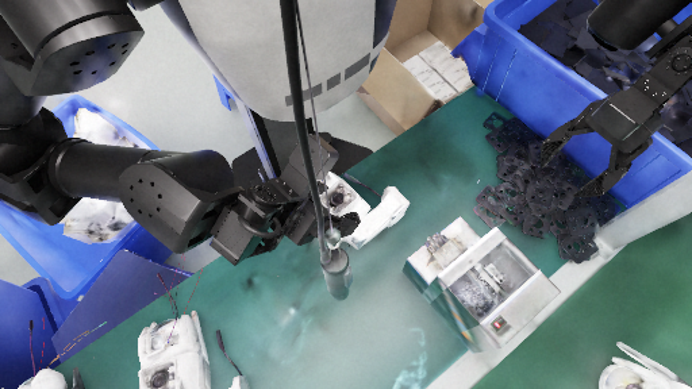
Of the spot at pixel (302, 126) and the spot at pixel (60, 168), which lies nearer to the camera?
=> The spot at pixel (302, 126), by the look of it.
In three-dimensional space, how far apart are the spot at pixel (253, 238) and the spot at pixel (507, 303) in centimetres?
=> Just about 38.5 centimeters.
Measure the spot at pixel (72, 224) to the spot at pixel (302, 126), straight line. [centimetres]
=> 148.3 centimeters or so.
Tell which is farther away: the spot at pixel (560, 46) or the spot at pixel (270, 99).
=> The spot at pixel (560, 46) is the farther one.
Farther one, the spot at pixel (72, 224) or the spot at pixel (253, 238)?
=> Probably the spot at pixel (72, 224).
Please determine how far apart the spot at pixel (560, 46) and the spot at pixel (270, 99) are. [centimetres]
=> It's about 70.4 centimeters.
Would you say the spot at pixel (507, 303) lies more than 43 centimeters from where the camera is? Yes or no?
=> yes
